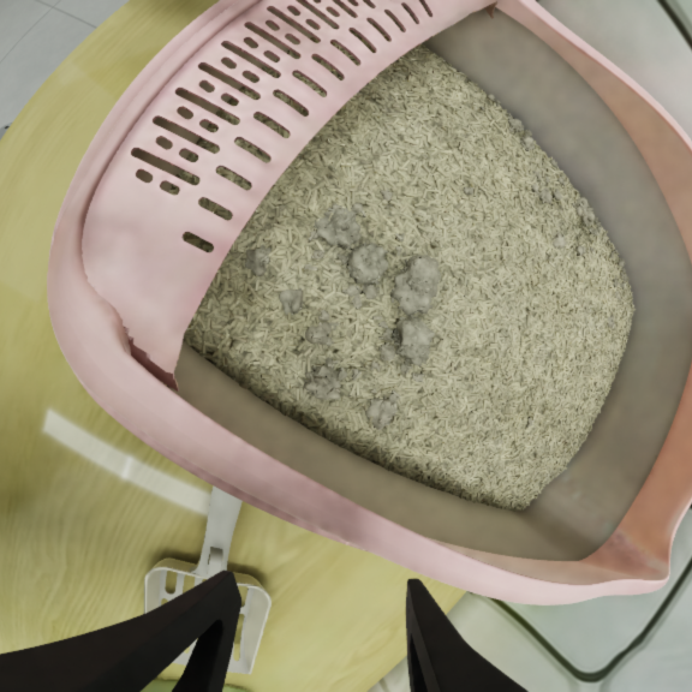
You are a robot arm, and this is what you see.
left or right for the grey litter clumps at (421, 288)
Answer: right
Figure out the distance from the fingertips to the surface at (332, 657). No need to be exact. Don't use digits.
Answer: thirty-four centimetres
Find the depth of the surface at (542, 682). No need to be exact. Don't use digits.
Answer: twenty-one centimetres
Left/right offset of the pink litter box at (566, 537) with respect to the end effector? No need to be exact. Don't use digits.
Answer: eighteen centimetres to the right
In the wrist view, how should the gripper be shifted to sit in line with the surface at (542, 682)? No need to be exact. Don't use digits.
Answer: seventeen centimetres to the right and twenty-seven centimetres down
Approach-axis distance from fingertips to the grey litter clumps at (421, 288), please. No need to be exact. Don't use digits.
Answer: fifteen centimetres
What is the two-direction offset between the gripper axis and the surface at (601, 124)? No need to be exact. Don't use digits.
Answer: eighteen centimetres to the right and twenty-one centimetres up
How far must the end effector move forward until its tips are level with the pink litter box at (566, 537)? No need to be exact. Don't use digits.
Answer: sixteen centimetres
